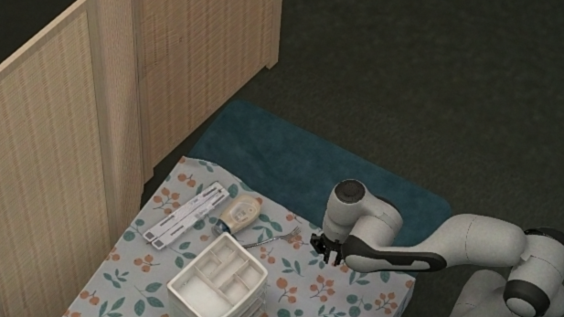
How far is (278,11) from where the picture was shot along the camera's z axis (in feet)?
16.11

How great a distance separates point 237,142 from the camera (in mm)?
4124

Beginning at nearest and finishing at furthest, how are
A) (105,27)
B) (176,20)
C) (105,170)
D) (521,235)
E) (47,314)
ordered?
1. (521,235)
2. (105,27)
3. (105,170)
4. (47,314)
5. (176,20)

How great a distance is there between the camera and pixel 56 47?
3.16 meters

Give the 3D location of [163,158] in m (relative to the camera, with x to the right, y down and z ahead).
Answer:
(-0.404, 0.000, 4.874)

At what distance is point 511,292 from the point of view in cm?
312.3

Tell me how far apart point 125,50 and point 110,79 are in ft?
1.17

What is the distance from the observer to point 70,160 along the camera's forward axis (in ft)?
11.64

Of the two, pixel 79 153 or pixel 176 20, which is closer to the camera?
pixel 79 153

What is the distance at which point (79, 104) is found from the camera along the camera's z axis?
134.22 inches

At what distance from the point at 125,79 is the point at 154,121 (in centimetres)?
66.2

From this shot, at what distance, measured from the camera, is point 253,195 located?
403.1cm

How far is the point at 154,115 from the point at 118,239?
652mm

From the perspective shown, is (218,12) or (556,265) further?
(218,12)

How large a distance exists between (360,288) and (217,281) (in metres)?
0.44

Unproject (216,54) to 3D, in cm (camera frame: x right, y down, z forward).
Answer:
(-21.7, -34.3, 471.8)

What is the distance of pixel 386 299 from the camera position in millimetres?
3876
